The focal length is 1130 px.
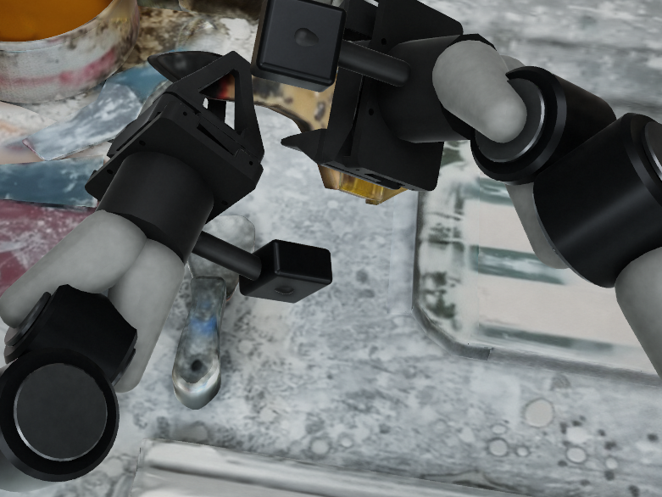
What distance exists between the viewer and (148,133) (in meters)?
0.603

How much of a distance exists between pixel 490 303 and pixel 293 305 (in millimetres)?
153

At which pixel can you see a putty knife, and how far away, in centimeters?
[200,369], 81.3 centimeters

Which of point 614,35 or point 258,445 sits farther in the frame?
point 614,35

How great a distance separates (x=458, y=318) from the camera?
0.862 m

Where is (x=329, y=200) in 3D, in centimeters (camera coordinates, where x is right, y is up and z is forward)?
(-0.1, 4.0, 94.1)

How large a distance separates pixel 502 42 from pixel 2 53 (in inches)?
16.43

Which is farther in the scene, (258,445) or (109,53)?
(109,53)

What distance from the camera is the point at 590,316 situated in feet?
2.851

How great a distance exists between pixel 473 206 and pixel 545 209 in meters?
0.409

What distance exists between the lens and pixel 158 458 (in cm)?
79.9

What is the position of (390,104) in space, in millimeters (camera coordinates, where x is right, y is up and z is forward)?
(32, 78, 612)

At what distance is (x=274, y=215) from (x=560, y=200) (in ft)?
1.476

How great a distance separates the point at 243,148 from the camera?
63.2 cm

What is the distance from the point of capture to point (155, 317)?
0.598m

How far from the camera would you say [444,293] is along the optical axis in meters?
0.873

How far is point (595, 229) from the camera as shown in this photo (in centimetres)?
49.6

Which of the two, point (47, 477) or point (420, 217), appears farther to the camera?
point (420, 217)
